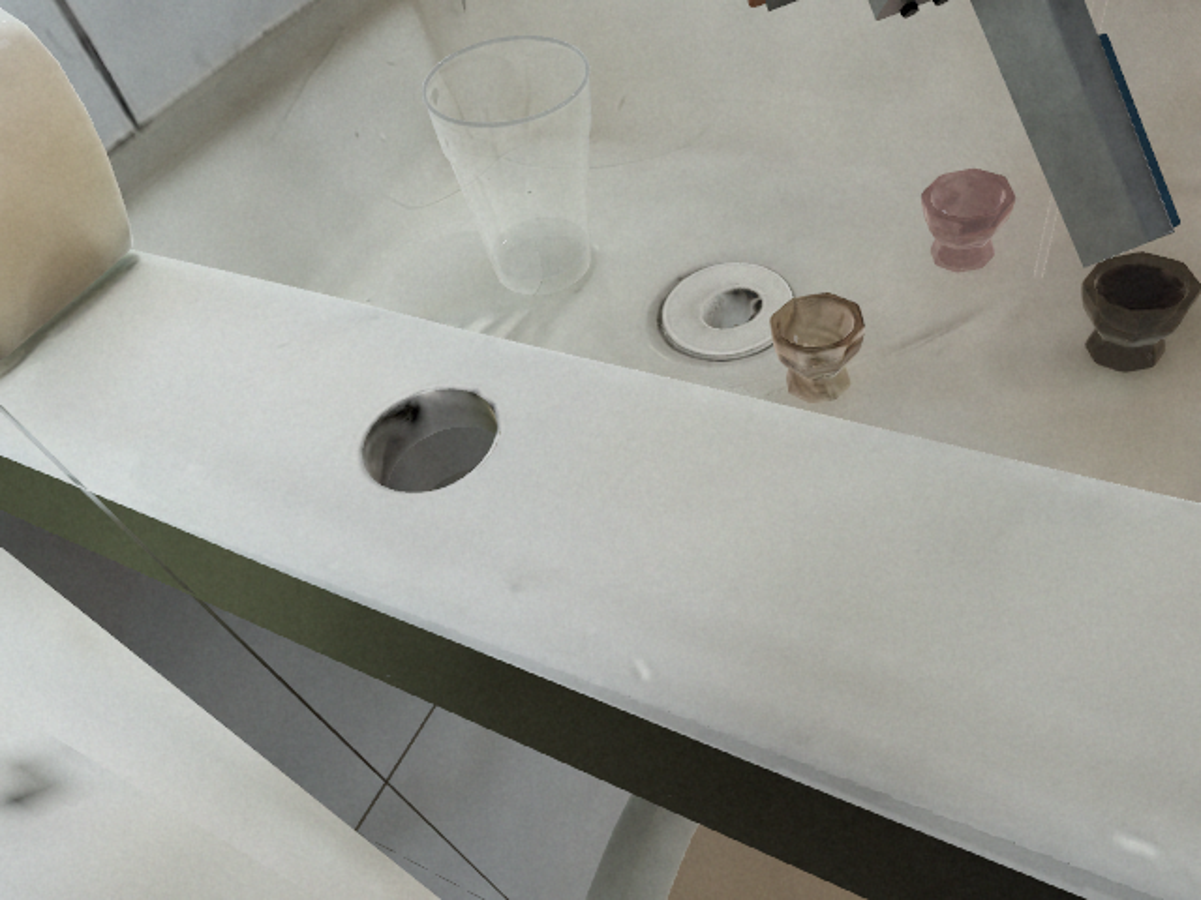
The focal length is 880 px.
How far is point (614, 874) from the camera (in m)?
0.47
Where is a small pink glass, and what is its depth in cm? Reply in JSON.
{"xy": [965, 240], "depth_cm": 35.9}
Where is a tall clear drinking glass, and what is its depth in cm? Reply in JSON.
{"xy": [533, 205], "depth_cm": 37.5}
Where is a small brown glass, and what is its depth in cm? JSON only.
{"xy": [804, 325], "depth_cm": 34.9}
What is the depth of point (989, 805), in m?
0.13
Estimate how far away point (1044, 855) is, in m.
0.13
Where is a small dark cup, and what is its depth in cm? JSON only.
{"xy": [1121, 302], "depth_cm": 30.5}
